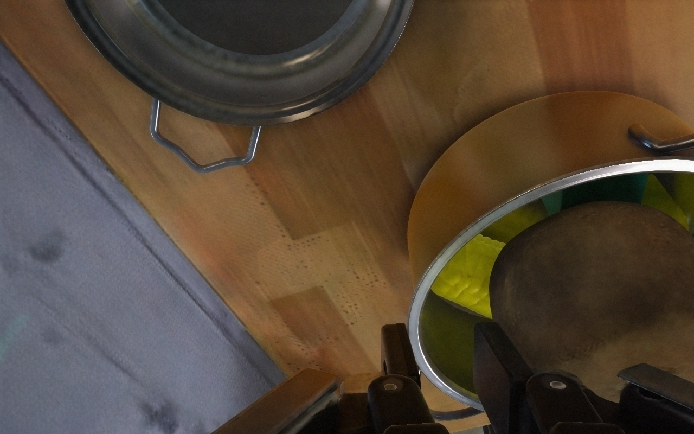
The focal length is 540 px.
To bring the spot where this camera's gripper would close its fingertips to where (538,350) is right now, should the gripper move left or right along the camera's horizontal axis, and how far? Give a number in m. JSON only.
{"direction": "right", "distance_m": 0.030}

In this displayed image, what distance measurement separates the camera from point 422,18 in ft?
0.604

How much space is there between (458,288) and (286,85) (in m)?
0.106

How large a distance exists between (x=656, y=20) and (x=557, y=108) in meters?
0.047

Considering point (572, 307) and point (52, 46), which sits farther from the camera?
point (52, 46)

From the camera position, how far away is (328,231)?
24.5cm

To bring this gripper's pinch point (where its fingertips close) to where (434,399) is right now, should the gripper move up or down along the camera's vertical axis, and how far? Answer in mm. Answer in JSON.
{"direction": "down", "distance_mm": 73}

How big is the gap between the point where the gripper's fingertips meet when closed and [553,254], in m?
0.047

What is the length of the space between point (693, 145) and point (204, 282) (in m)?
0.209

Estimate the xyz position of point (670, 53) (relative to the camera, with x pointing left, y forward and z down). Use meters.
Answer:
(-0.117, 0.193, -0.059)

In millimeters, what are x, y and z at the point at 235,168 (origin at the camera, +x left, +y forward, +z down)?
(46, 223, -20)

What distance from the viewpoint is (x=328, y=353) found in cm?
30.3

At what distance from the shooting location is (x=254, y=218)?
240mm

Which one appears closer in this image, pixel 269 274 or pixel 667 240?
pixel 667 240

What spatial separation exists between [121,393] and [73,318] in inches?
1.27

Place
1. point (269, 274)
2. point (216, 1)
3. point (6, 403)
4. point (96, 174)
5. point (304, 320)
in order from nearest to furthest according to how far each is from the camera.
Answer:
point (6, 403), point (216, 1), point (96, 174), point (269, 274), point (304, 320)

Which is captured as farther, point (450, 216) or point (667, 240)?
point (450, 216)

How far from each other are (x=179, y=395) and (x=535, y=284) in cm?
14.7

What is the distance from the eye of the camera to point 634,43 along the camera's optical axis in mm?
190

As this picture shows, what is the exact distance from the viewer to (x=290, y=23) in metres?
0.184

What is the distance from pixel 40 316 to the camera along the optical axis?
168 mm

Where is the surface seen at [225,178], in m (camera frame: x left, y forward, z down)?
(0.051, 0.226, -0.016)

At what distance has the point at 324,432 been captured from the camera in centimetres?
11.1

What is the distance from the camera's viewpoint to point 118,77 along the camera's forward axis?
0.645 ft

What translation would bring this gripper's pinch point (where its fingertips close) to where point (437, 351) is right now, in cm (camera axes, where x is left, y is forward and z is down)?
(-0.8, 5.5, 1.5)

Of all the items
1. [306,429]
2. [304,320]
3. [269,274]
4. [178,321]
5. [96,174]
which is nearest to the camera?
[306,429]
